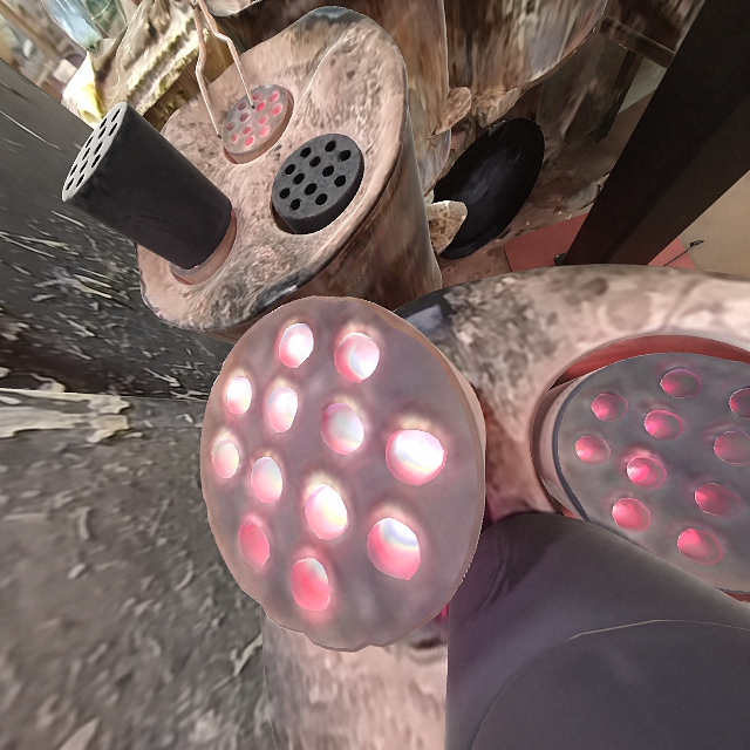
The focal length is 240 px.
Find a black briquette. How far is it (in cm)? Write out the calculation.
Position in the image: (334, 164)
Edges: (282, 217), (356, 143)
Span in the image = √((356 - 282)² + (217 - 143)²) = 105 px
Real span ≈ 9.9 cm
Depth = focal length · real span / span in the image = 240 · 9.9 / 105 = 22.6 cm
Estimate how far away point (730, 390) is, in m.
0.107
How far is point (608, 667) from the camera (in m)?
0.039
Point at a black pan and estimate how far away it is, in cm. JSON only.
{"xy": [508, 163], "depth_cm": 77.5}
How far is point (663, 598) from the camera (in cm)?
5.2
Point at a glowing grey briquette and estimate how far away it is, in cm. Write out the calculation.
Position in the image: (265, 122)
Edges: (228, 151), (286, 92)
Span in the image = √((286 - 228)² + (151 - 92)²) = 83 px
Real span ≈ 9.8 cm
Depth = focal length · real span / span in the image = 240 · 9.8 / 83 = 28.3 cm
